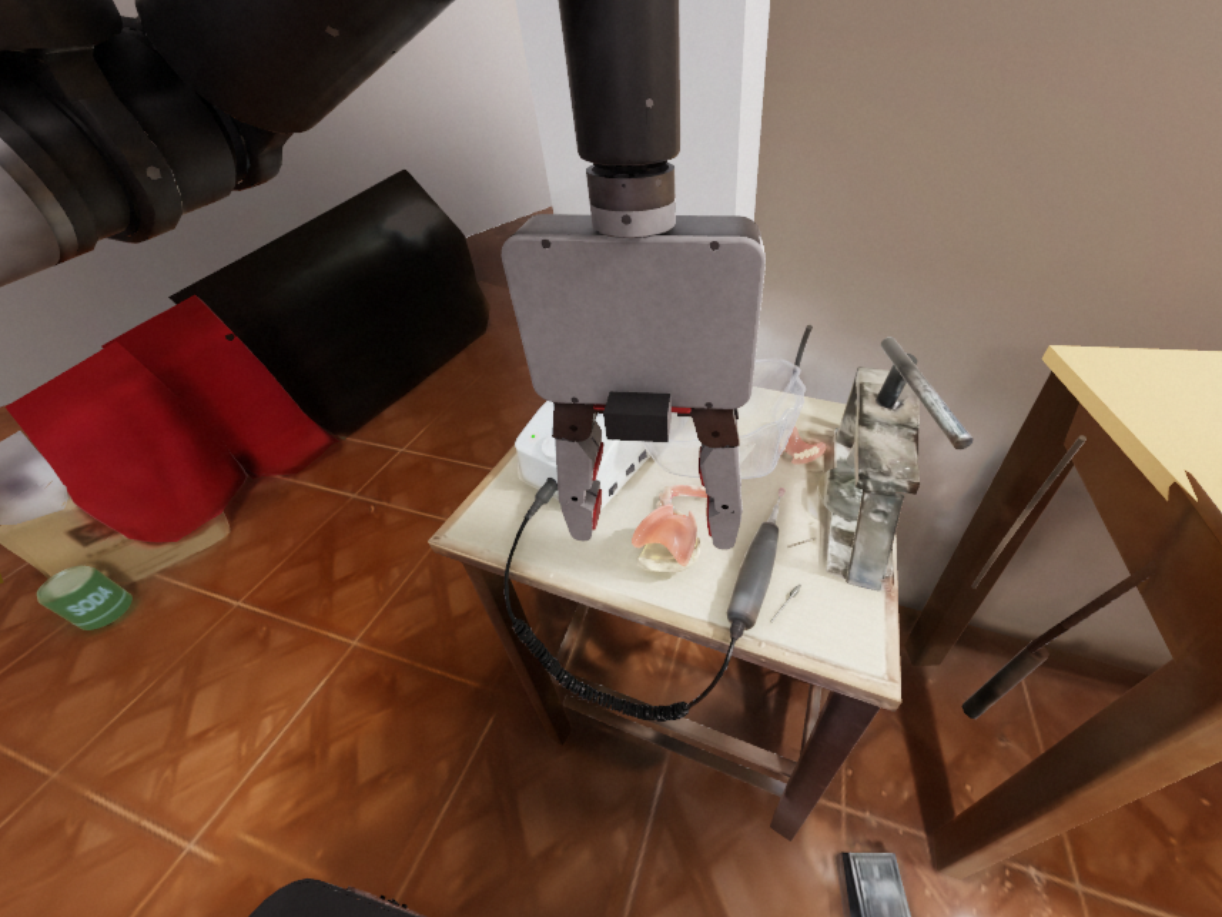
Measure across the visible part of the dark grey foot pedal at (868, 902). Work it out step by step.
True size ≈ 9.5 cm
Edge pixels: (842, 906), (906, 897)
Size in pixels = √((906 - 842)² + (906 - 897)²) = 65 px
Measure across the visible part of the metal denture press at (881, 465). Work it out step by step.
True size ≈ 20.1 cm
Edge pixels: (825, 568), (928, 381)
Size in pixels = √((928 - 825)² + (568 - 381)²) = 213 px
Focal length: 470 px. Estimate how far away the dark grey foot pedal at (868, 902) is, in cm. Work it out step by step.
Distance = focal length × true size / size in pixels = 470 × 9.5 / 65 = 68.7 cm
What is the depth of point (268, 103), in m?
0.201
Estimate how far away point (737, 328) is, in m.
0.274
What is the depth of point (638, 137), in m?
0.215
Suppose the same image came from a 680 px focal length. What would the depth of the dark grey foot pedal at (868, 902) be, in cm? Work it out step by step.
Distance = focal length × true size / size in pixels = 680 × 9.5 / 65 = 99.4 cm
